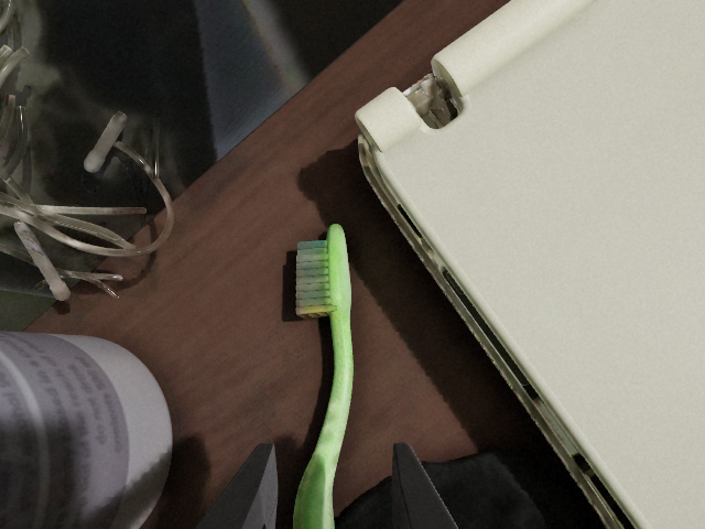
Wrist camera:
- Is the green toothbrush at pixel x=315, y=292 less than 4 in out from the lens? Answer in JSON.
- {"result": false}
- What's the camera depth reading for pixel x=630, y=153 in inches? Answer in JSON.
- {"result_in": 5.2}
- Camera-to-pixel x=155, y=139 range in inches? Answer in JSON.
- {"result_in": 6.6}
